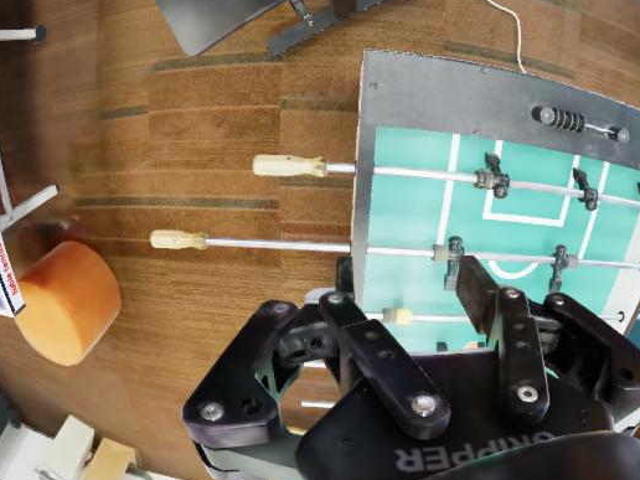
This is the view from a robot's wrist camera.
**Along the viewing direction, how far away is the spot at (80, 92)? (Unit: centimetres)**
132 centimetres

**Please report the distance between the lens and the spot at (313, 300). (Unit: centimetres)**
13 centimetres

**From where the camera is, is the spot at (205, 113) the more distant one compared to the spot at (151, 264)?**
no

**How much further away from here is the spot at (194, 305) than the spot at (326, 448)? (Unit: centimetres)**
169 centimetres

